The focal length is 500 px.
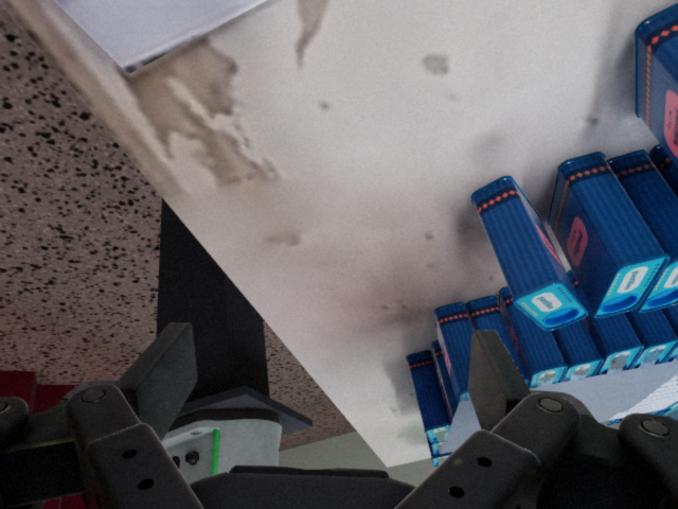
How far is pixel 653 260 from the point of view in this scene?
0.310 m

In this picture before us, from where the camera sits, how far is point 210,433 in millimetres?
668

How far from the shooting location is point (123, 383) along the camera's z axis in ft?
0.392

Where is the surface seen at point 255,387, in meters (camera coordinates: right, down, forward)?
(-0.133, 0.212, 0.792)

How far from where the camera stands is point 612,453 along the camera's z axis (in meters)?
0.100

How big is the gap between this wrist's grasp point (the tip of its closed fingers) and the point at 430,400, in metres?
0.471

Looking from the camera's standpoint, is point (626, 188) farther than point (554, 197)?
No

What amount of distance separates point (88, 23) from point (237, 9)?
67 mm

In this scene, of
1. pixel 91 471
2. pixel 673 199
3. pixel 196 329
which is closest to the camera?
pixel 91 471

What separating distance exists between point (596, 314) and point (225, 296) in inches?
22.29

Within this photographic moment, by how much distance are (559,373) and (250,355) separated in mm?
488

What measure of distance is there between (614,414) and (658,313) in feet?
0.906

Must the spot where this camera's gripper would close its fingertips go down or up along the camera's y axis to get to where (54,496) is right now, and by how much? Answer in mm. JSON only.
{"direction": "down", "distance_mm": 26}

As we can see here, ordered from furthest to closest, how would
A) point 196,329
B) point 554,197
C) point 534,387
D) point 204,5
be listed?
1. point 196,329
2. point 534,387
3. point 554,197
4. point 204,5

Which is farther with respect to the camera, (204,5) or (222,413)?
(222,413)

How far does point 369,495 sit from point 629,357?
0.491 meters

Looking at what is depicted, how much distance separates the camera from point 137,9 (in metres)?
0.222

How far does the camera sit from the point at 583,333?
1.586 ft

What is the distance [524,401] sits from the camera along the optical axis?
0.348 ft

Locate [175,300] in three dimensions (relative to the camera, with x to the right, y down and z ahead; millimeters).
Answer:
(-274, 77, 829)

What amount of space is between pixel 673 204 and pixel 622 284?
0.065m

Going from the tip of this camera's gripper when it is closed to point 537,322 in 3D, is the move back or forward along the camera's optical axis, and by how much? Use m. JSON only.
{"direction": "forward", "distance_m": 0.199}

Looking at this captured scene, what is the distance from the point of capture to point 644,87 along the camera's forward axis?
29.9cm

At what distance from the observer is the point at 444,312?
0.528 meters

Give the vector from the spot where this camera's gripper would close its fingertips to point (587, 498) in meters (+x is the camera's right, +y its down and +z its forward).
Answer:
(0.052, 0.022, -0.065)

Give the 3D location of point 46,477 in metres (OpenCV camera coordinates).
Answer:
(-0.063, 0.048, 0.106)
